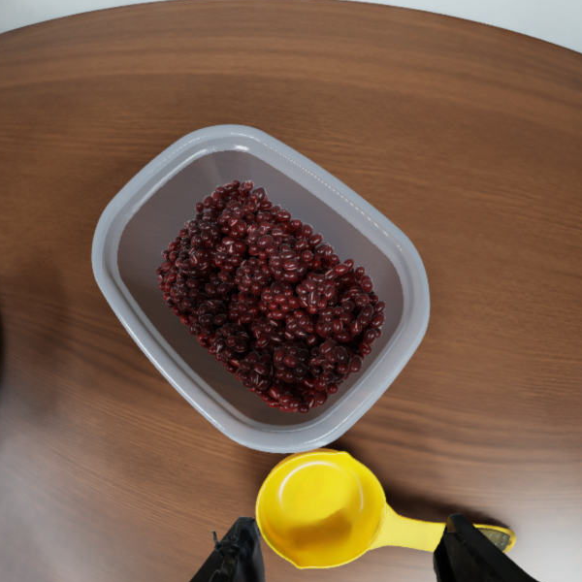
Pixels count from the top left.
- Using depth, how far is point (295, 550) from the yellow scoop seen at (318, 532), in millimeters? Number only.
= 21
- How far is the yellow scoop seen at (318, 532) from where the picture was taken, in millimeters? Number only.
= 192
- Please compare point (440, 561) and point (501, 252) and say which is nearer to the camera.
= point (440, 561)
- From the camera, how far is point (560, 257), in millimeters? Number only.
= 226
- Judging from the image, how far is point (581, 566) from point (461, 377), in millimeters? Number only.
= 168
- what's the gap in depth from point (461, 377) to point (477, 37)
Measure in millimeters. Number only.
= 90
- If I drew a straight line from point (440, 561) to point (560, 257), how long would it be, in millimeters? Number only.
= 232
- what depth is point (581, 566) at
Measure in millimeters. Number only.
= 159
